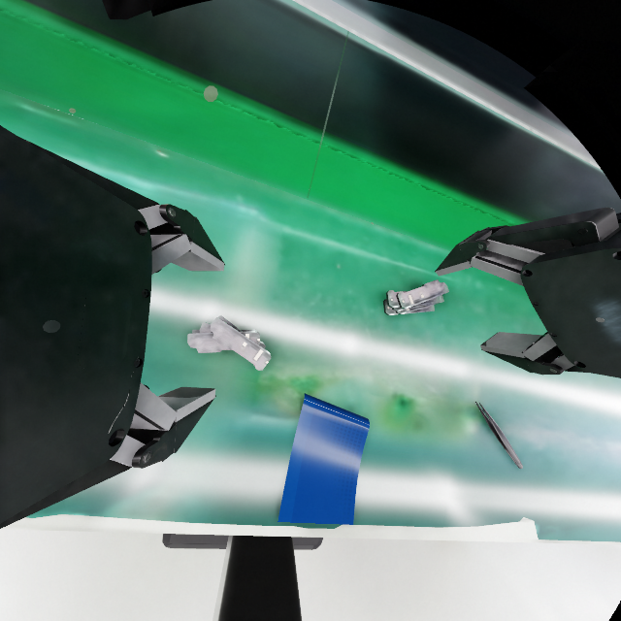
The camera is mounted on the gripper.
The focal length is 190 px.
tool-frame move to the metal brackets located at column 414, row 297:
8.1 inches right / 1.6 inches up / 4.1 inches forward.
in-plane offset from the gripper axis to the blue sheet located at column 331, row 480:
3.8 inches right / 7.0 inches down.
the tweezers located at column 508, row 446 lateral position vs fingertips:
13.9 inches right.
